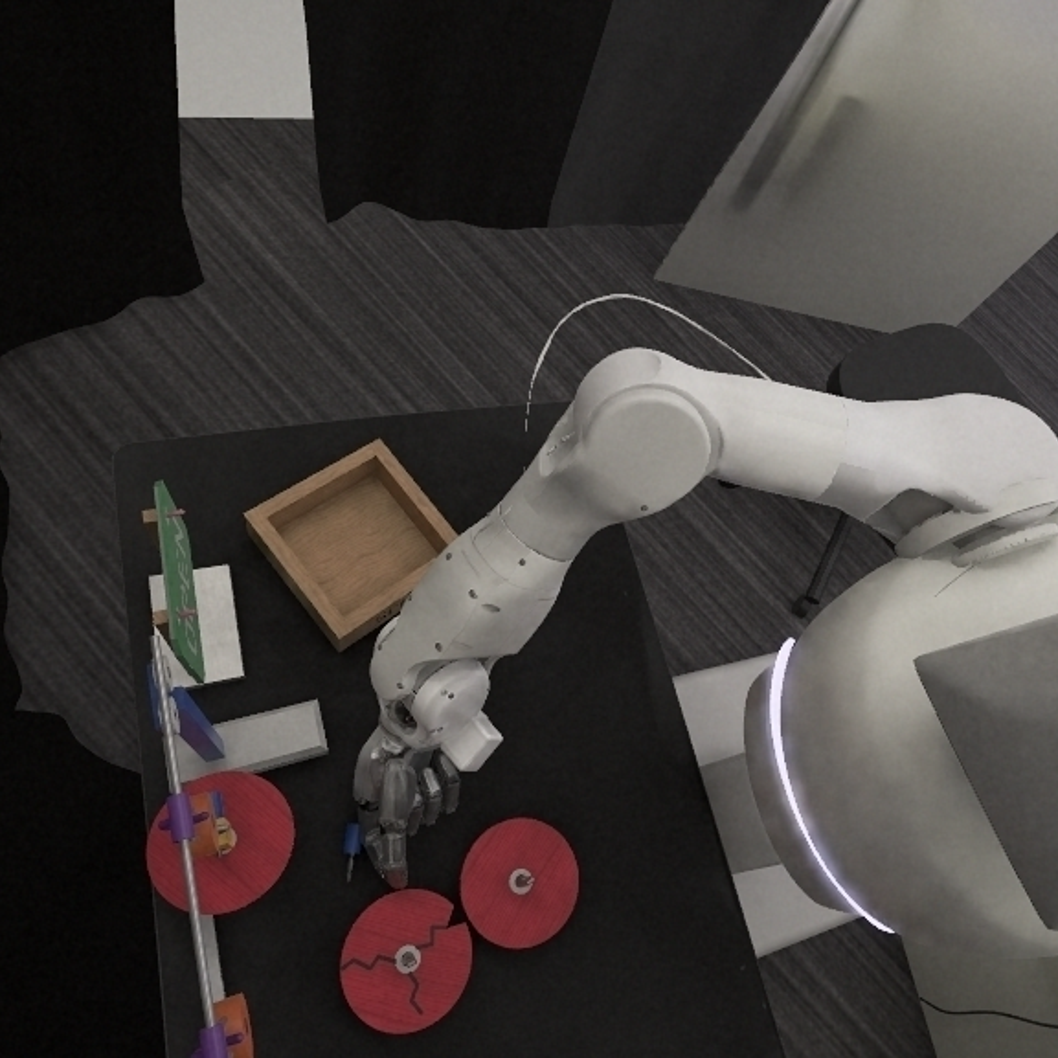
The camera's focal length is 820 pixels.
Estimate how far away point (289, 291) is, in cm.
194.9
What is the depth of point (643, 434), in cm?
61.0
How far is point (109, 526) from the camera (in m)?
1.623
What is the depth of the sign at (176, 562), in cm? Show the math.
True span ≈ 17.1 cm
Edge pixels: (168, 492), (189, 673)
Span in pixels = √((189 - 168)² + (673 - 492)²) = 182 px
Distance from the camera = focal length × true span / span in pixels = 820 × 17.1 / 182 = 77.0 cm
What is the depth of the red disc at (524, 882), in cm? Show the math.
True span ≈ 12.4 cm
Edge pixels: (459, 882), (578, 882)
Span in pixels = 578 - 459 = 119 px
Distance from the camera = focal length × true span / span in pixels = 820 × 12.4 / 119 = 85.4 cm
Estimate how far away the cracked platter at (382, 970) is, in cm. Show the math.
True span ≈ 12.2 cm
Edge pixels: (342, 961), (471, 961)
Span in pixels = 471 - 342 = 129 px
Distance from the camera = focal length × true span / span in pixels = 820 × 12.2 / 129 = 77.6 cm
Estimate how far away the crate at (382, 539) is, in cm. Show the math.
True span ≈ 18.3 cm
Edge pixels: (289, 587), (418, 488)
Span in pixels = √((418 - 289)² + (587 - 488)²) = 163 px
Distance from the camera = focal length × true span / span in pixels = 820 × 18.3 / 163 = 92.1 cm
